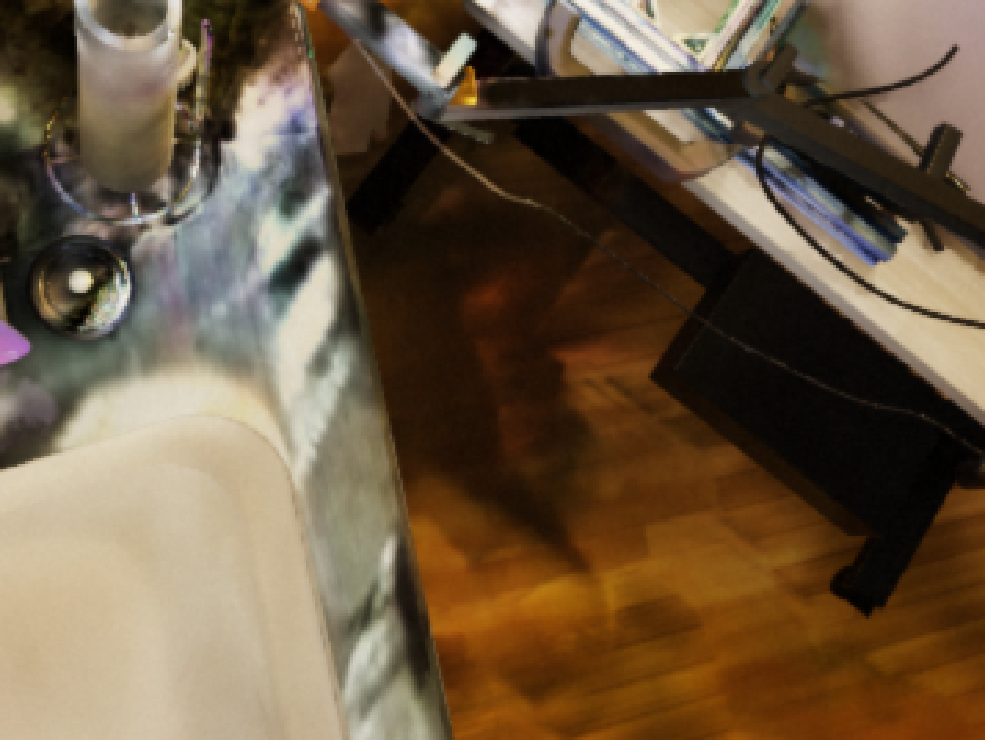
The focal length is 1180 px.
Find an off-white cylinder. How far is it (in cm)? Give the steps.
Location: (142, 122)
Endpoints: (80, 73), (175, 73)
Size in the image = 175 − 80 = 95 px
Physical size ≈ 6.1 cm
Depth = focal length × physical size / size in the image = 1180 × 6.1 / 95 = 75.8 cm
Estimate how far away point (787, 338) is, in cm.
188.3
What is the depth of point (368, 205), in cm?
187.4
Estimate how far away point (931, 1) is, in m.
1.25
